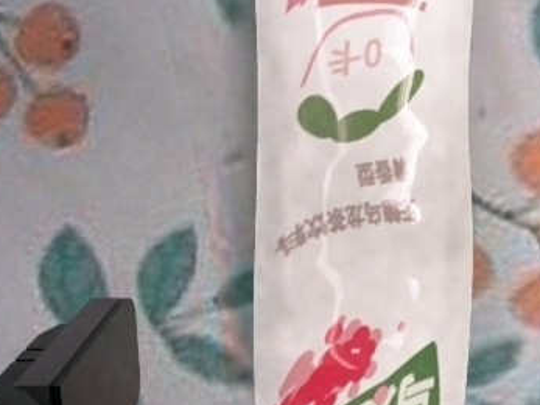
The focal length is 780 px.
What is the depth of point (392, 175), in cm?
18.6
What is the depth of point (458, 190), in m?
0.192
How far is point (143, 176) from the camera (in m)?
0.246
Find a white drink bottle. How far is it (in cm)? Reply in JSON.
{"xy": [382, 123], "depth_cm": 18.4}
